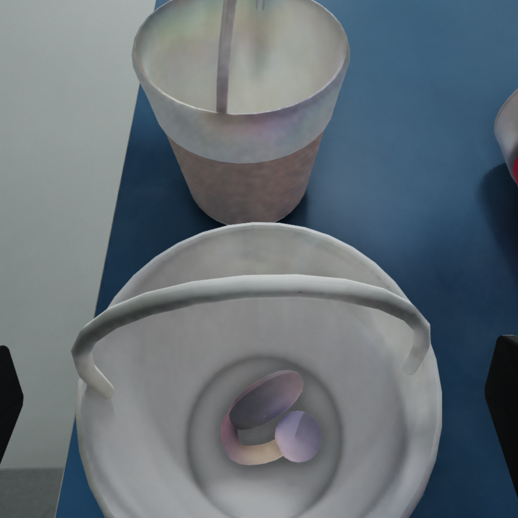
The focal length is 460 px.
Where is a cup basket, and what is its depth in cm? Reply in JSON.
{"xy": [225, 79], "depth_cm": 12.9}
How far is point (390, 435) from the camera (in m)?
0.11
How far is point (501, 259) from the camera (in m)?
0.20
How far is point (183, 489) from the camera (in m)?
0.13
